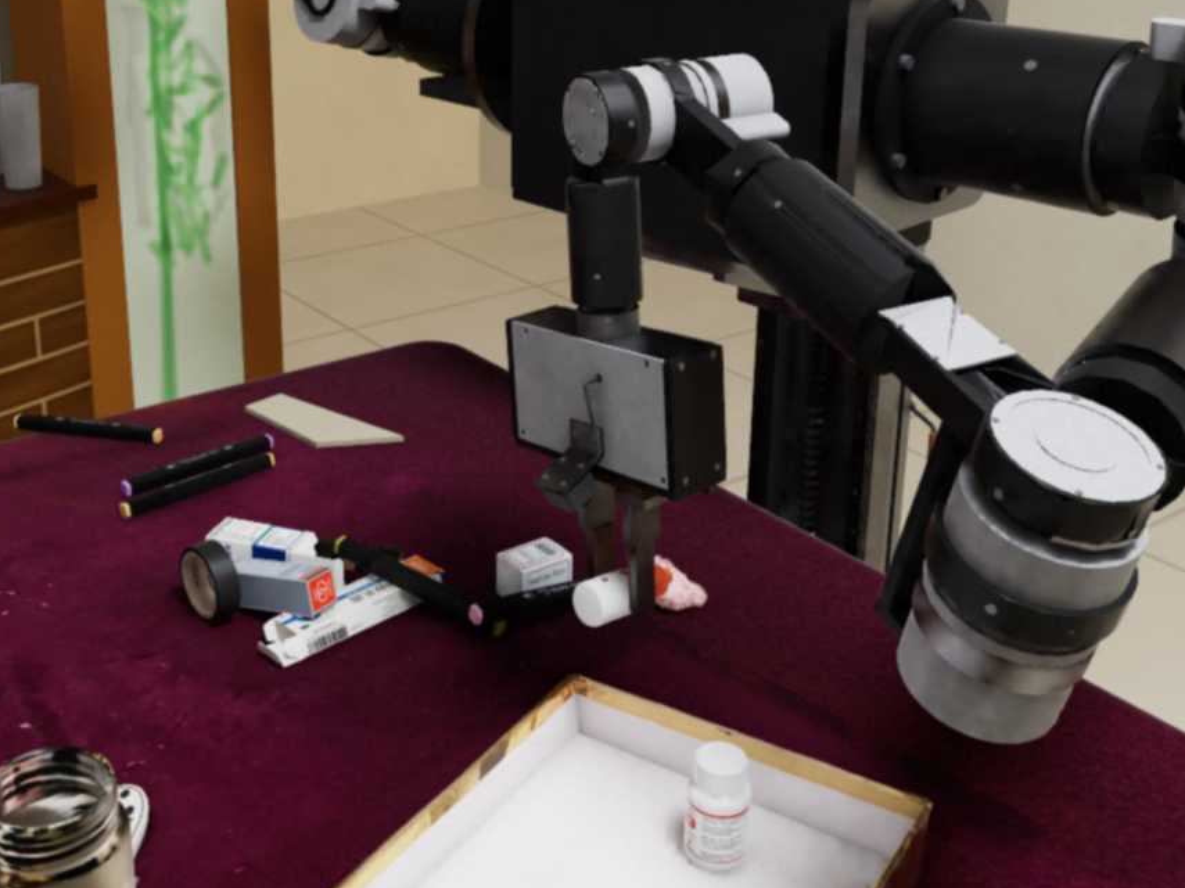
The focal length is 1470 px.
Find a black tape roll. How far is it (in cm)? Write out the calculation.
Pixel: (201, 599)
Endpoints: (197, 543), (223, 619)
Apparent size = √((223 − 197)² + (619 − 543)²) = 80 px
Real size ≈ 5.8 cm
Depth = focal length × real size ÷ apparent size = 1470 × 5.8 ÷ 80 = 106.6 cm
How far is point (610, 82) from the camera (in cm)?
83.5
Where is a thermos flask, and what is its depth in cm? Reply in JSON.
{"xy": [53, 805], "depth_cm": 65.4}
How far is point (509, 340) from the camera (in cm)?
92.0
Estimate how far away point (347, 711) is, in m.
0.97
